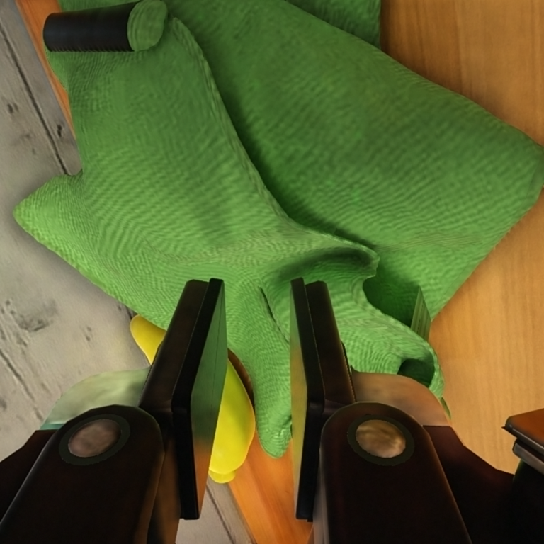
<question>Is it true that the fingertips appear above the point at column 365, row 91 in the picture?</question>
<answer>no</answer>
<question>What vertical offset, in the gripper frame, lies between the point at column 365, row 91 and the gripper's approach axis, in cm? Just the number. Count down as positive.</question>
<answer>-4.2</answer>
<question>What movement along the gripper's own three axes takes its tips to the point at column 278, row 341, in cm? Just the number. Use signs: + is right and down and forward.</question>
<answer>(0.6, 4.3, 5.6)</answer>
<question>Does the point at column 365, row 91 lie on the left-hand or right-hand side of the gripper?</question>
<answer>right</answer>
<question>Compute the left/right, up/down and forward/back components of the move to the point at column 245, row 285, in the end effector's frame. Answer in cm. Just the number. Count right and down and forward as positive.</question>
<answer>(-0.7, 2.7, 6.8)</answer>
